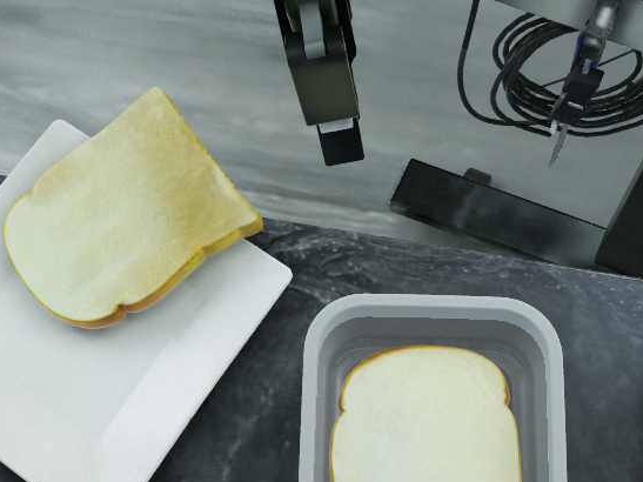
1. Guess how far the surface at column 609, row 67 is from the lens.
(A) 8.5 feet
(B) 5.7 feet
(B)
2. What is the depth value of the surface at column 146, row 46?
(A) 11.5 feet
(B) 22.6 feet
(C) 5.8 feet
(C)
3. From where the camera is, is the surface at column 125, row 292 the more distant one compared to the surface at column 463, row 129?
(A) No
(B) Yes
(A)
